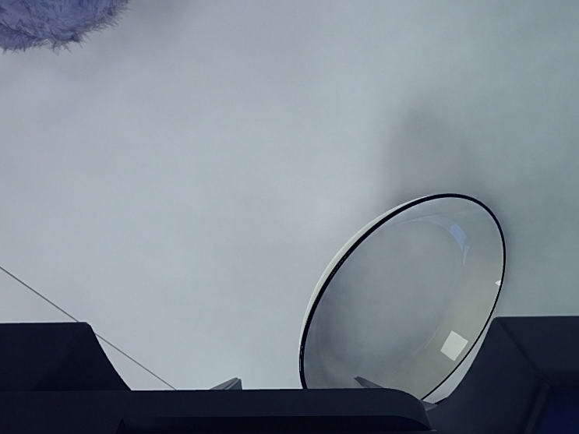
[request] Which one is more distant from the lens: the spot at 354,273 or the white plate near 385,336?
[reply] the white plate near 385,336
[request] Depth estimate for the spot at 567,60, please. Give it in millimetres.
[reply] 220 millimetres
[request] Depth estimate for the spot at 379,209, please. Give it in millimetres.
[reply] 327 millimetres
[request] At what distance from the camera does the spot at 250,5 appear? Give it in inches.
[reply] 10.9 inches
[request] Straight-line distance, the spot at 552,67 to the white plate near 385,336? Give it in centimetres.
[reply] 20.8 centimetres
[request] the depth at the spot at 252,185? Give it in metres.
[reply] 0.371 metres
